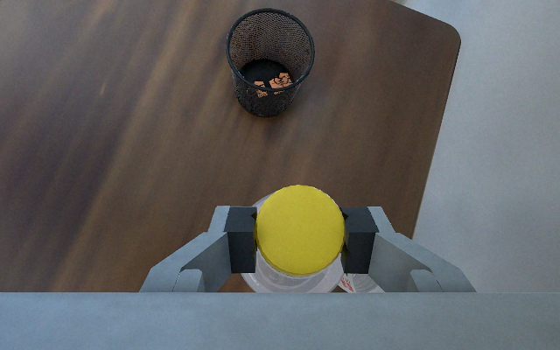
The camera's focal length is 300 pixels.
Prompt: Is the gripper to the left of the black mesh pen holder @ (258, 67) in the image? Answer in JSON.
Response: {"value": false}

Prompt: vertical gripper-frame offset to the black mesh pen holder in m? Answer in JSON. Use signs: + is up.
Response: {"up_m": 0.008}

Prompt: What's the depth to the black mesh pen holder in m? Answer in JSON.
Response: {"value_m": 0.405}

